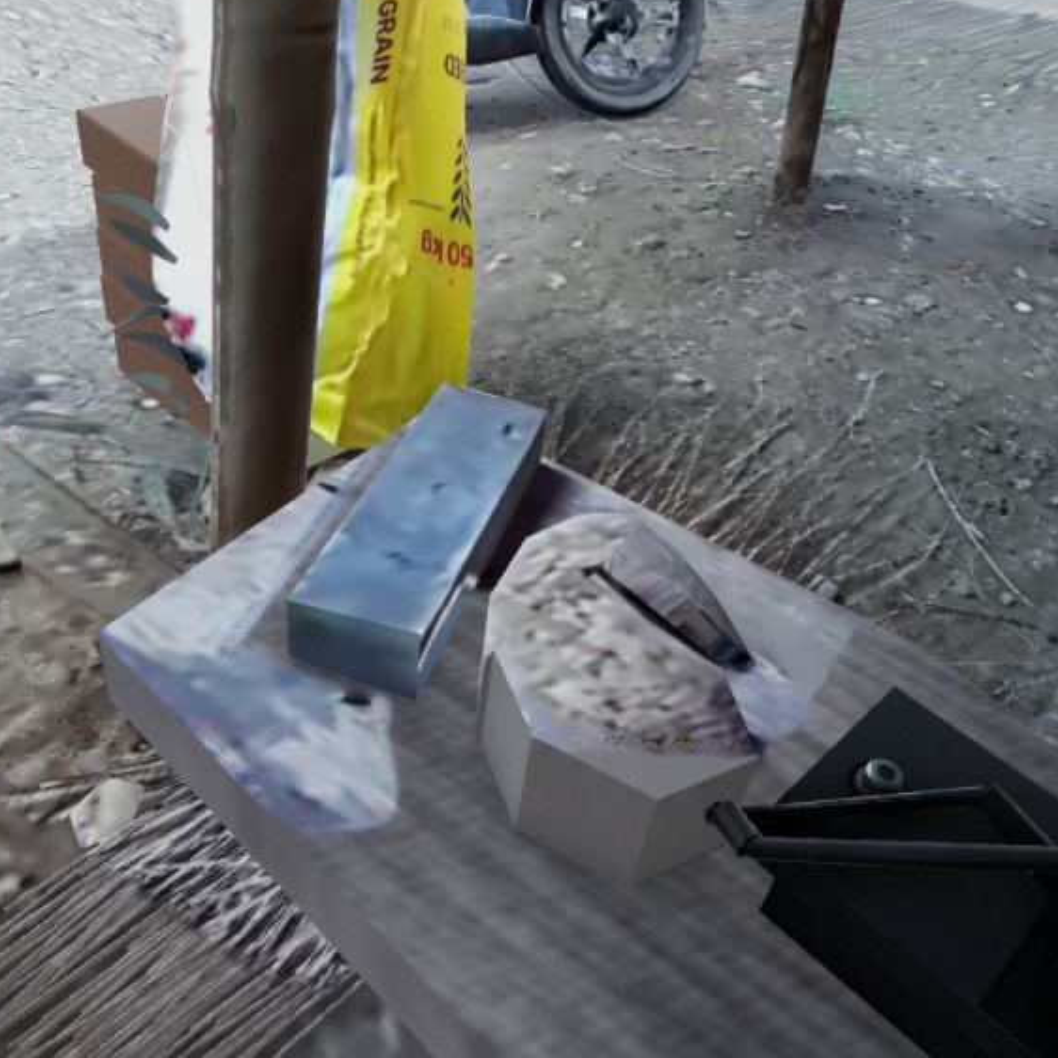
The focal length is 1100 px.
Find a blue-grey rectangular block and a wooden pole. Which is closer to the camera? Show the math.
Blue-grey rectangular block: at (413, 552), depth ~ 34.5 cm
Wooden pole: at (255, 400), depth ~ 74.3 cm
Comparison: 34.5 < 74.3
Closer: blue-grey rectangular block
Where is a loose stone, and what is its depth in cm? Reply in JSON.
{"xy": [95, 808], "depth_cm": 80.1}
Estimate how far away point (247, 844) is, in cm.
32.3
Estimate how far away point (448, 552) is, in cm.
34.6
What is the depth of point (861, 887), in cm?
27.1
